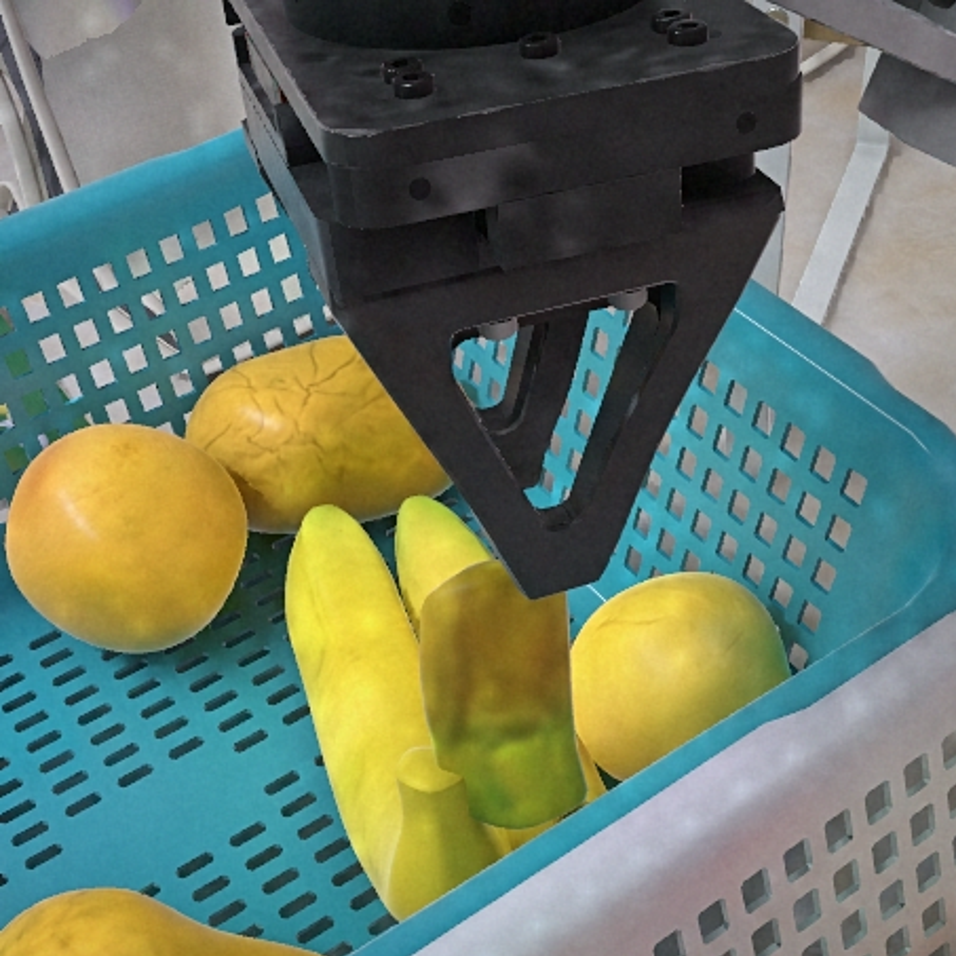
Operator: Estimate the camera's range to the teal plastic basket at (919, 518). (in centimeters) A rough figure will do.
Robot: 36 centimetres
Operator: Ignore everything else; how wide is the orange yellow fruit at (131, 496) in centimeters? A rough figure will do.
Robot: 6 centimetres
Operator: i need the depth for the orange yellow fruit at (131, 496)
(in centimeters) A rough figure will do.
Robot: 43 centimetres
